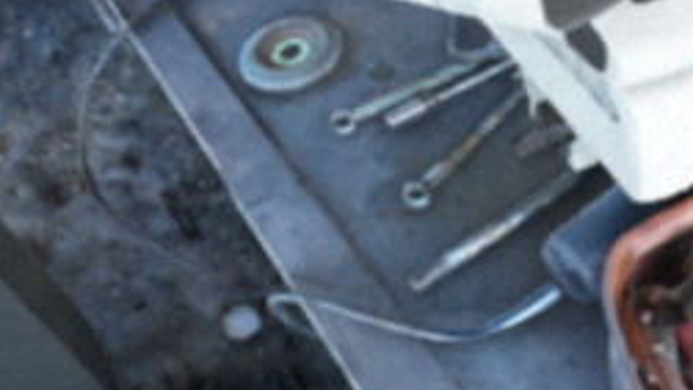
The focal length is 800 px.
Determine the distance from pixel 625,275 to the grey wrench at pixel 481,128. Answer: 223 mm
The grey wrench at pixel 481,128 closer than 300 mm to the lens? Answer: no
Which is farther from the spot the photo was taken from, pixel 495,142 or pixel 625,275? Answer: pixel 495,142
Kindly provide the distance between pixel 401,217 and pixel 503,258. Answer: 93 mm
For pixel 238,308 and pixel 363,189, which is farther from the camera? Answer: pixel 238,308
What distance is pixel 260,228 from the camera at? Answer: 684 mm
